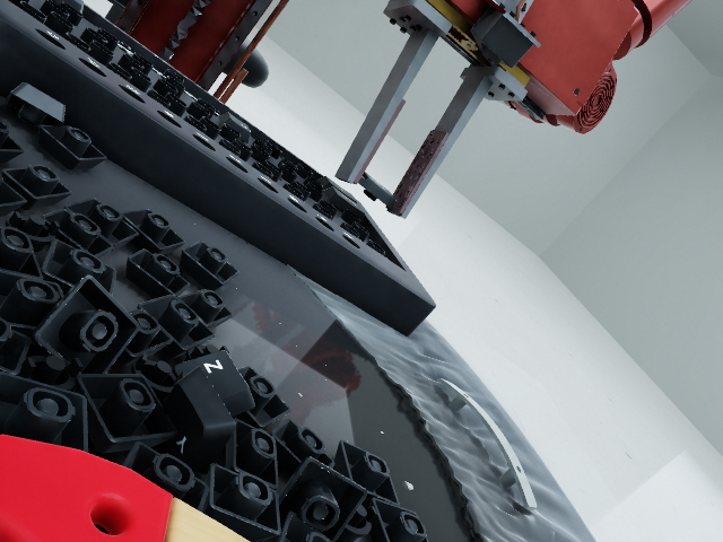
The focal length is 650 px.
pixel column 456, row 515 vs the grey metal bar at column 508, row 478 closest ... pixel column 456, row 515
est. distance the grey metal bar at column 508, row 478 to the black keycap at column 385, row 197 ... 0.180 m
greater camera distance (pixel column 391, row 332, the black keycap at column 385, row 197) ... the black keycap at column 385, row 197
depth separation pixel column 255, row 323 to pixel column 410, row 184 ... 0.154 m
